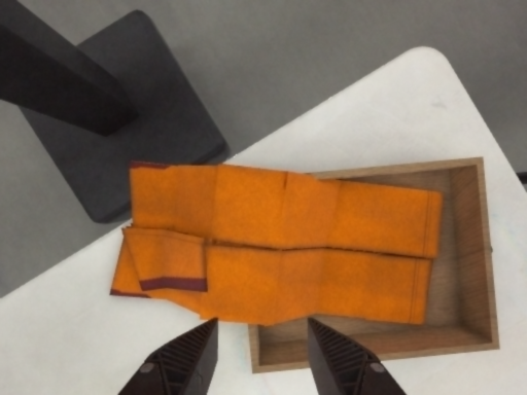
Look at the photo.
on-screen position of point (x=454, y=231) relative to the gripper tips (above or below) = Above.
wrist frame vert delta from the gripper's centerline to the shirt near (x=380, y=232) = Up: 5.7 centimeters.
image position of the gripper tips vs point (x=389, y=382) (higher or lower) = Higher.
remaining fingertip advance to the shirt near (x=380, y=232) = 11.3 centimeters.
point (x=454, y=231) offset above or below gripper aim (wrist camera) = Up: 5.7 centimeters.
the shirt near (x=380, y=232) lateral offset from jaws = Right: 14.2 centimeters.
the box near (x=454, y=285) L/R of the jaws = Right.
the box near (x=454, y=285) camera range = 26.6 centimeters.
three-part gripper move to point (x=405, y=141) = Right: 18.2 centimeters; up: 17.3 centimeters; forward: 11.7 centimeters.
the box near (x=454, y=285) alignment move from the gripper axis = Right: 24.3 centimeters; down: 1.0 centimeters.
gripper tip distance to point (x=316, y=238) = 12.9 centimeters.
